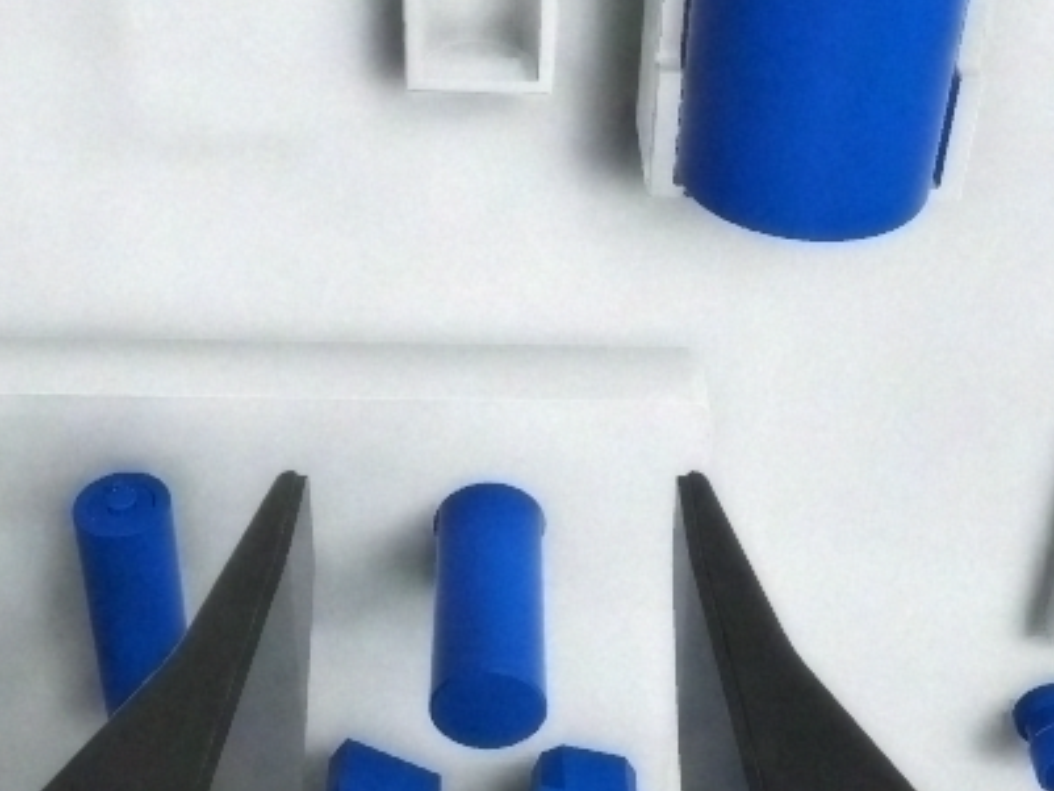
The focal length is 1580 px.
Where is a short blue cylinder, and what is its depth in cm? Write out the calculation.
Location: (498, 587)
Edge pixels: (487, 484), (487, 748)
Size in pixels = 748 - 484 = 264 px
Physical size ≈ 3.9 cm
Depth = focal length × physical size / size in pixels = 1580 × 3.9 / 264 = 23.3 cm
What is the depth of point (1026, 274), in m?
0.23
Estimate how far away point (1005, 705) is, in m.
0.28
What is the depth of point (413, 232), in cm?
22.8
